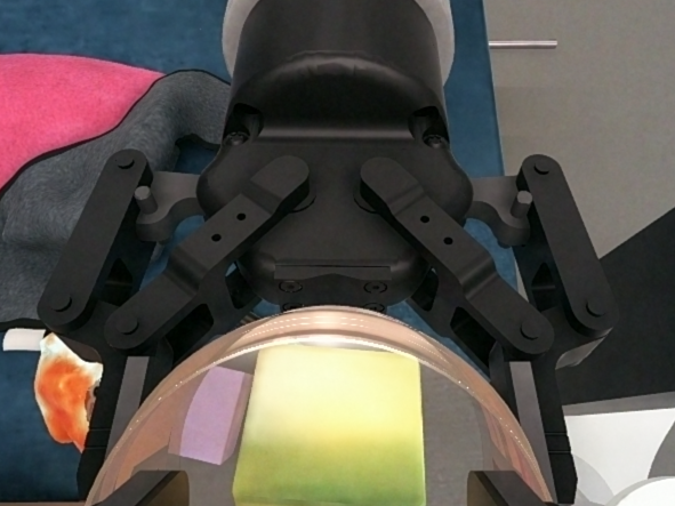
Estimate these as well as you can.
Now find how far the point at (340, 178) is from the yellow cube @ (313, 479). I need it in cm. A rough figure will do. 9
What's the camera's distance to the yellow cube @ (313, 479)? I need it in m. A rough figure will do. 0.10
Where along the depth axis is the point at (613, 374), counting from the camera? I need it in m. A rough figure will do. 0.52
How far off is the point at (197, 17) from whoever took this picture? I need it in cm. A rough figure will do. 45
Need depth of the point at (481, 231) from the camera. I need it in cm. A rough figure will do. 39
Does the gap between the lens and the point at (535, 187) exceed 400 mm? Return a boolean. False
